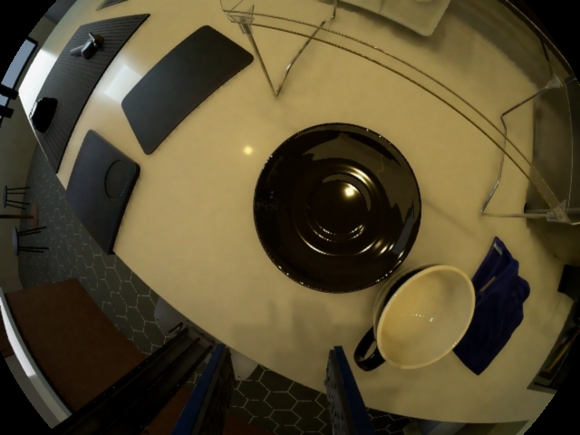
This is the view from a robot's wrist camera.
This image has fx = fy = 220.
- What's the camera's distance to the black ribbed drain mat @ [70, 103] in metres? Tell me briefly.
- Roughly 0.281 m from the viewpoint.
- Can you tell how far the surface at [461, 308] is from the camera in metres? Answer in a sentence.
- The surface at [461, 308] sits about 0.158 m away.
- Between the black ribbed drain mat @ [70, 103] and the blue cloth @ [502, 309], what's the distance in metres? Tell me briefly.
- Just about 0.912 m.
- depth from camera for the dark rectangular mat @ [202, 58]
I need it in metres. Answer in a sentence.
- It's about 0.242 m away.
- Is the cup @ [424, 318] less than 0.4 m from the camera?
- Yes
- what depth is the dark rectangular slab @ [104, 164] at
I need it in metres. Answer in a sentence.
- It's 0.249 m away.
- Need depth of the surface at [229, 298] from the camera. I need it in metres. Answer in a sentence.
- It's 0.236 m away.
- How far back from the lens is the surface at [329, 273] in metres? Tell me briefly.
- 0.198 m or so.
